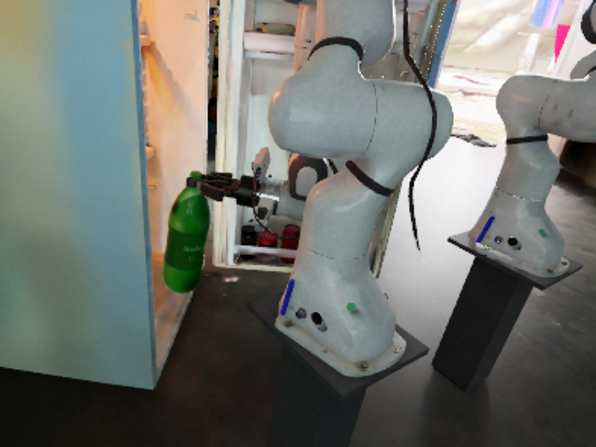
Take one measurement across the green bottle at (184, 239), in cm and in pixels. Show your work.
Real size ≈ 10.1 cm
Opposite edges: (166, 237), (206, 243)
Size in pixels = √((206 - 166)² + (243 - 237)²) = 40 px
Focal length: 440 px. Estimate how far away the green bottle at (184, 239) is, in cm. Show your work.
Depth = focal length · real size / size in pixels = 440 · 10.1 / 40 = 111.1 cm
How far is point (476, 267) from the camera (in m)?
1.084
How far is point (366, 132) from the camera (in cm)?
55.7
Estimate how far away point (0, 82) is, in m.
0.757
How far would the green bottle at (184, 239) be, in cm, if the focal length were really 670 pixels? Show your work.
Depth = focal length · real size / size in pixels = 670 · 10.1 / 40 = 169.2 cm
